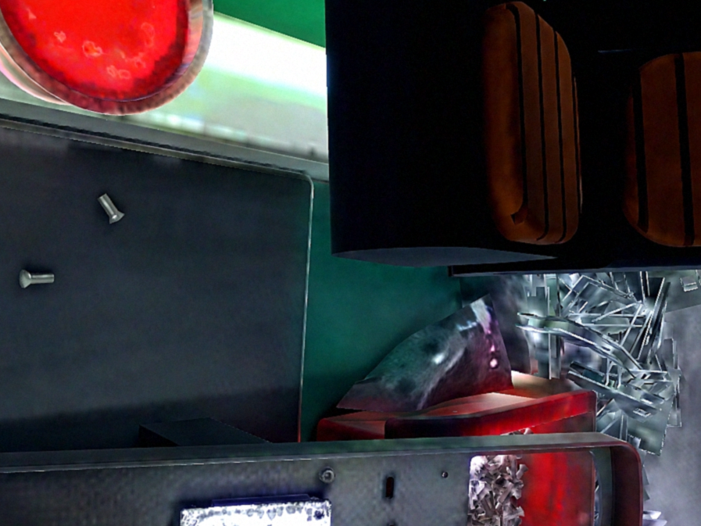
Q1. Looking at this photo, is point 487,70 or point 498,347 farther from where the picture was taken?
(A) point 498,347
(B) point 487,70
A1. A

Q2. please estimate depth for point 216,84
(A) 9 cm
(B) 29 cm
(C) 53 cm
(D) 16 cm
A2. B

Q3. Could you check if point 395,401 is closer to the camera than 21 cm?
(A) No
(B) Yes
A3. A

